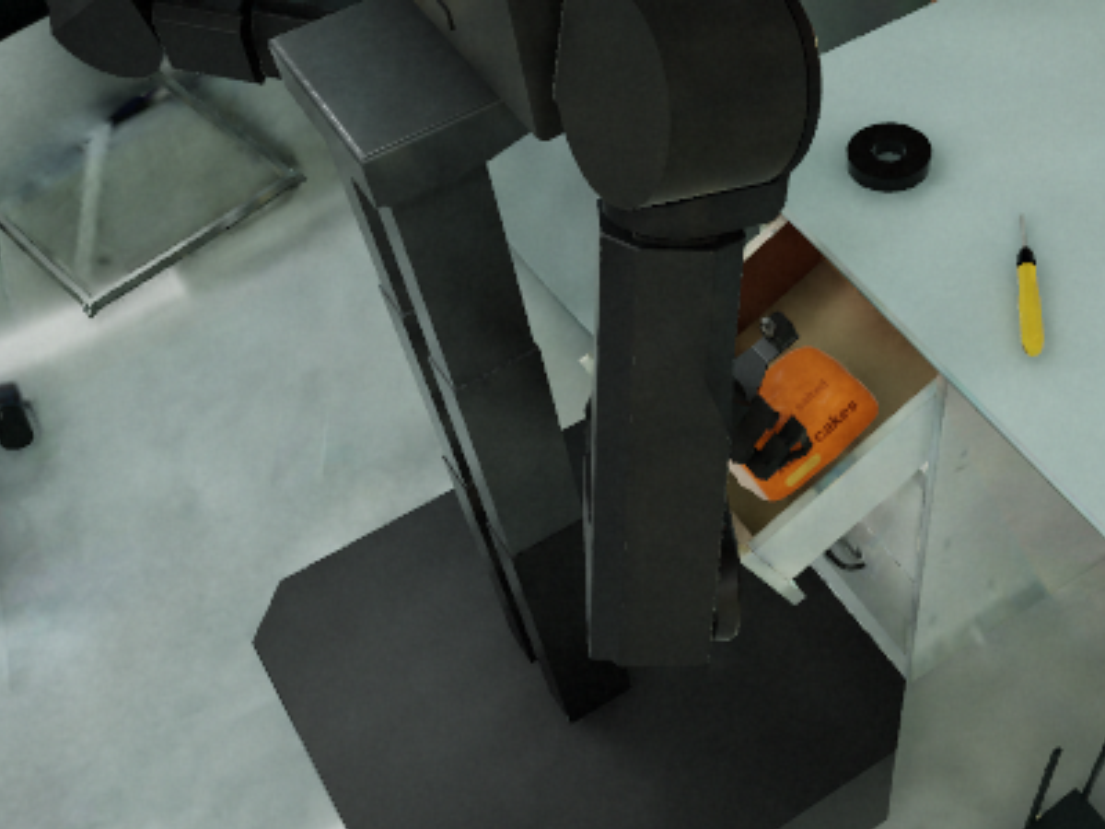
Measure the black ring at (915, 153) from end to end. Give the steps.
Real span ≈ 8.0 cm
Opposite edges: (846, 157), (930, 157)
Span in pixels = 930 - 846 = 84 px
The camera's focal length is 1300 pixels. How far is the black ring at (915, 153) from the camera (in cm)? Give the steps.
Depth = focal length * real span / span in pixels = 1300 * 8.0 / 84 = 123.8 cm
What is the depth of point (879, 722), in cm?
144.9
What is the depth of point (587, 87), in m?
0.72
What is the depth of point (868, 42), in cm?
136.7
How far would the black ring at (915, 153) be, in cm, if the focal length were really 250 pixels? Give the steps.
Depth = focal length * real span / span in pixels = 250 * 8.0 / 84 = 23.8 cm
